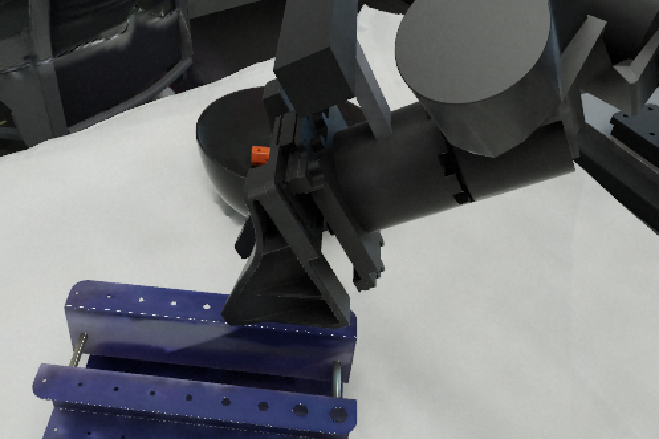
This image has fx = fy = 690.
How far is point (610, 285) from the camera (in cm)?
58.2
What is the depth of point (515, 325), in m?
0.55
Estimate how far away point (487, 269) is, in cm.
59.3
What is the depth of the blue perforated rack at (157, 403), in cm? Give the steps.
Real size ≈ 18.7 cm
Edge pixels: (32, 386), (356, 415)
Apparent size = √((356 - 32)² + (415 - 386)²) = 325 px
Depth = focal length · real size / apparent size = 690 · 18.7 / 325 = 39.7 cm
